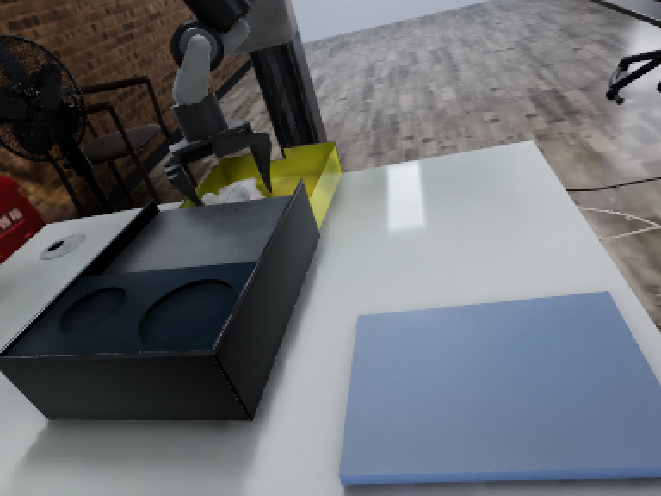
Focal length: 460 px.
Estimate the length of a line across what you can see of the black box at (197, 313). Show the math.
Real size ≈ 42.0 cm
Edge pixels: (92, 420), (342, 169)
Apparent size = √((342 − 92)² + (420 − 169)²) = 354 px
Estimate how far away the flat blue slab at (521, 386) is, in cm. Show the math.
Real size ≈ 20.9 cm
Edge pixels: (347, 391), (659, 383)
Apparent size = √((659 − 347)² + (391 − 383)²) = 312 px
Depth = focal length × real size ÷ apparent size = 460 × 20.9 ÷ 312 = 30.8 cm
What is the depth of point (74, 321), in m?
0.394
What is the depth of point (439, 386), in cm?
33.0
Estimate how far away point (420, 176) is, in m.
0.627
